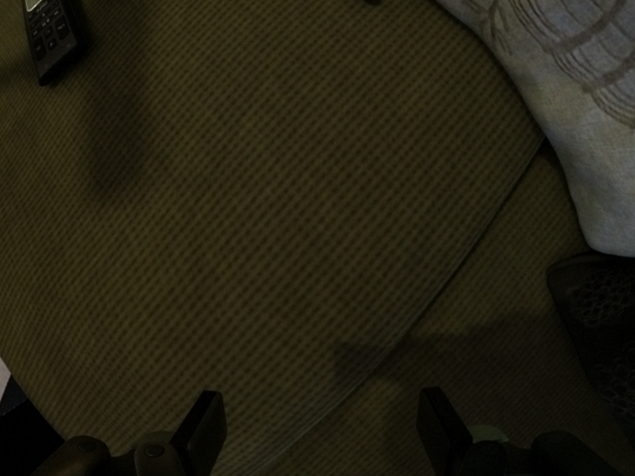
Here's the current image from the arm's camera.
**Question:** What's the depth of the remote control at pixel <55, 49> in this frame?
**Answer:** The camera depth at the remote control at pixel <55, 49> is 0.192 meters.

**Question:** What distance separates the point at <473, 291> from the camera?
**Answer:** Measured from the camera, the point at <473, 291> is 0.237 meters away.

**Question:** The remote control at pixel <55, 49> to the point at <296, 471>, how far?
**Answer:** The vector from the remote control at pixel <55, 49> to the point at <296, 471> has a length of 0.389 meters.

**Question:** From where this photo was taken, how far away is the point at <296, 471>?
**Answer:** The camera depth at the point at <296, 471> is 0.233 meters.

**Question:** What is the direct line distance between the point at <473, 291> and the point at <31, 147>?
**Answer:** The straight-line distance between the point at <473, 291> and the point at <31, 147> is 0.379 meters.

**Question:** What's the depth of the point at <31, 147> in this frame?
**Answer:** The z-distance from the camera to the point at <31, 147> is 0.219 meters.

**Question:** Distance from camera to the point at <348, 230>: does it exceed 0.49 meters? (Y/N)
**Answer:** N

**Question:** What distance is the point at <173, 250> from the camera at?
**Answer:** The estimated depth of the point at <173, 250> from the camera is 0.210 meters.

